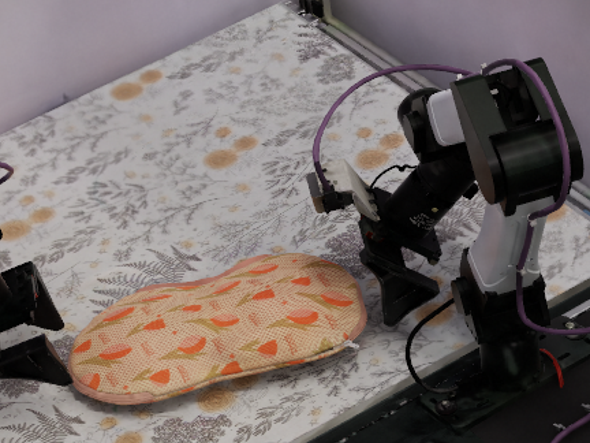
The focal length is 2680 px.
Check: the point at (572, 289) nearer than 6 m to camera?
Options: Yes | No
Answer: Yes
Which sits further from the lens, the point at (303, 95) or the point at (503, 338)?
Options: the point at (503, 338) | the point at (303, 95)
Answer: the point at (303, 95)
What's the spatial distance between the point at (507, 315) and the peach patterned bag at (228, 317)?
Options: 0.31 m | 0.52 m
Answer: 0.31 m
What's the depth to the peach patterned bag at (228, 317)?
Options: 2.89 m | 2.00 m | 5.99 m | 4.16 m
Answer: 2.89 m
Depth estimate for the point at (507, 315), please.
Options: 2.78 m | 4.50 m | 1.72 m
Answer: 2.78 m
